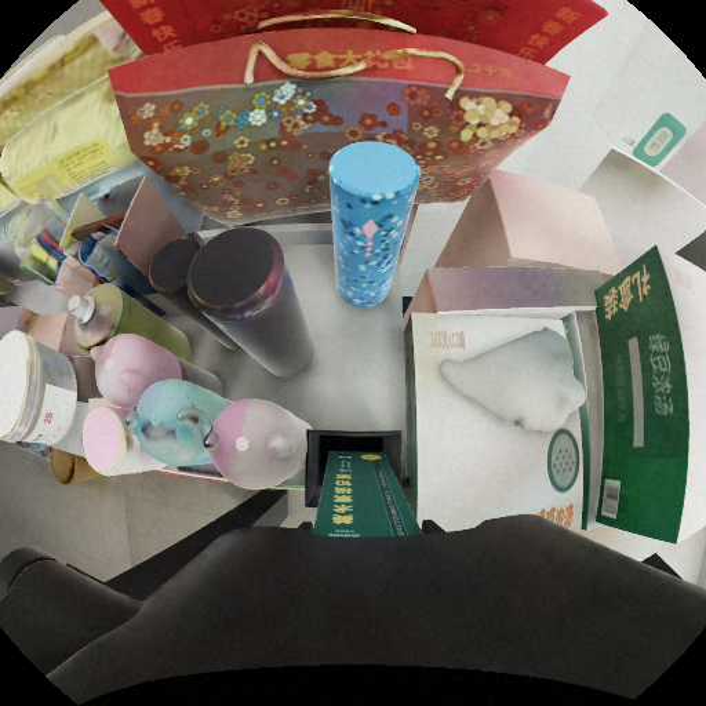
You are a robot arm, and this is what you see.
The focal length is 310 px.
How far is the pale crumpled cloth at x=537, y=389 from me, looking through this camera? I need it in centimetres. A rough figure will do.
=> Approx. 26 cm.
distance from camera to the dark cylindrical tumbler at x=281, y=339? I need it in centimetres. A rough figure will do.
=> Approx. 22 cm.
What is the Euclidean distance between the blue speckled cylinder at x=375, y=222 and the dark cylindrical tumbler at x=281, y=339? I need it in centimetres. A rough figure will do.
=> Approx. 11 cm.
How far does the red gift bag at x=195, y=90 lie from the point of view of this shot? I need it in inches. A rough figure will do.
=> Approx. 6 in.
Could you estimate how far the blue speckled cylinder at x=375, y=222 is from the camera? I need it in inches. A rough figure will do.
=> Approx. 8 in.
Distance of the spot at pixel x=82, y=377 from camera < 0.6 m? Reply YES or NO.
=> YES.
